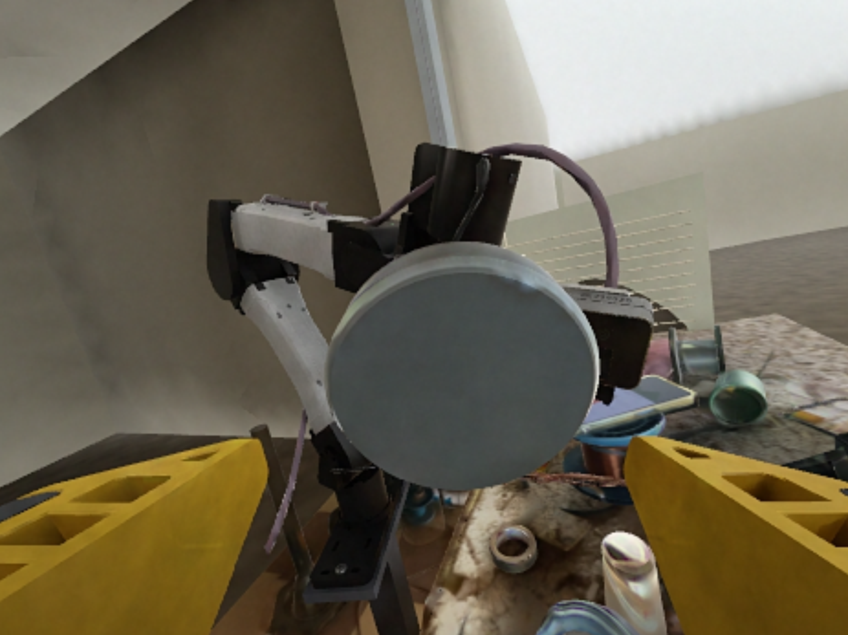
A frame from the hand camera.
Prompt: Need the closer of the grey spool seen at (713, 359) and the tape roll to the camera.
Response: The tape roll.

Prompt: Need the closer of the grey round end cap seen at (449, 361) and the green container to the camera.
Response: The grey round end cap.

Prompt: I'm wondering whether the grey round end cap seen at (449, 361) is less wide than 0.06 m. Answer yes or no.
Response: No.

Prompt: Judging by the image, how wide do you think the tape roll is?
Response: 0.049 m.

